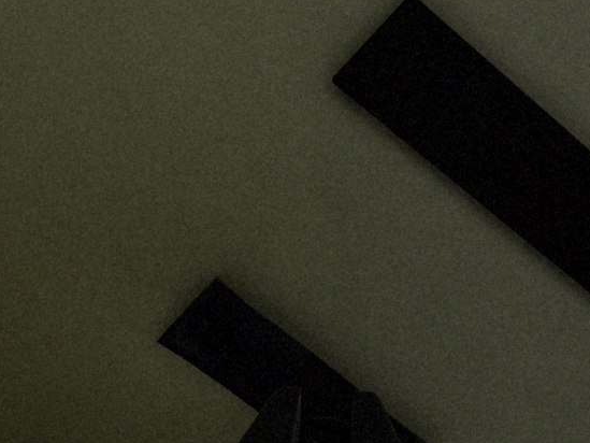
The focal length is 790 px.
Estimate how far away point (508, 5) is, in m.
0.097
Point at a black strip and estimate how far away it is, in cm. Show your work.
Pixel: (411, 65)
Edge pixels: (490, 211), (564, 128)
Size in pixels = √((564 - 490)² + (211 - 128)²) = 111 px
Actual size ≈ 1.5 cm
Distance from the camera = focal length · actual size / size in pixels = 790 · 1.5 / 111 = 10.7 cm
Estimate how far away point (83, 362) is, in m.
0.125
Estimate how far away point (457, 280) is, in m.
0.115
